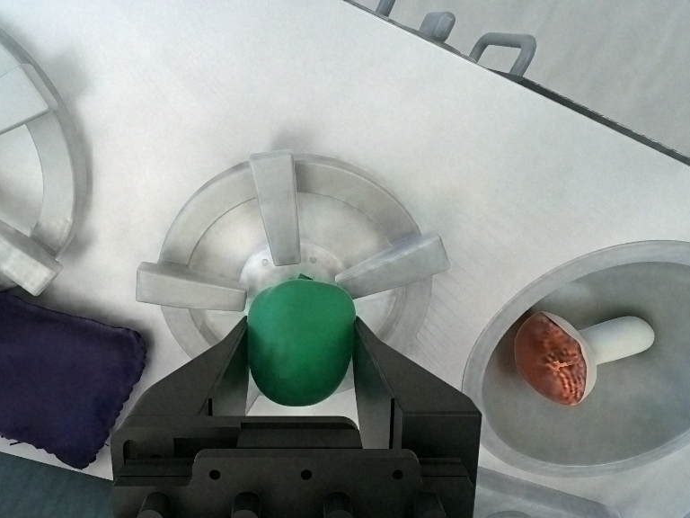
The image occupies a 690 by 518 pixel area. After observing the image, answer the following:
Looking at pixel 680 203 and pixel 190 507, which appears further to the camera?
pixel 680 203

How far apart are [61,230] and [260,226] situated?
3.44 inches

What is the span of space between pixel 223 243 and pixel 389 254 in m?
0.077

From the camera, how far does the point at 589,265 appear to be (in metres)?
0.241

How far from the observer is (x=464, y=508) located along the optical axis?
0.108m

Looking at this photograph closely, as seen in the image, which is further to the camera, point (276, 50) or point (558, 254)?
point (558, 254)

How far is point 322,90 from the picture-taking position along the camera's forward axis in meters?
0.193

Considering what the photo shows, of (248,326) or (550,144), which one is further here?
(550,144)

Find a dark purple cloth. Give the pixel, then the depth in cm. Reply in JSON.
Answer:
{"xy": [23, 397], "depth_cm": 23.8}

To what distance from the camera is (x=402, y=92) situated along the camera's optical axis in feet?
0.645

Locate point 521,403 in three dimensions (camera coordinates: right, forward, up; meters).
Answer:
(0.115, 0.325, -0.095)

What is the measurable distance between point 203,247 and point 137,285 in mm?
35

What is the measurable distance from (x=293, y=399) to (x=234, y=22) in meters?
0.146

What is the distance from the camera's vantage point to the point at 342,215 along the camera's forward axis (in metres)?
0.217

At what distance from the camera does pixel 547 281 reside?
24.3 centimetres

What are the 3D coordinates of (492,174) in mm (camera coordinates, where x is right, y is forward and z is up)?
(65, 216, 37)

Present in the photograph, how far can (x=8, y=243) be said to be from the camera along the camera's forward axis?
18.3cm

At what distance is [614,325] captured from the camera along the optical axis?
0.305 meters
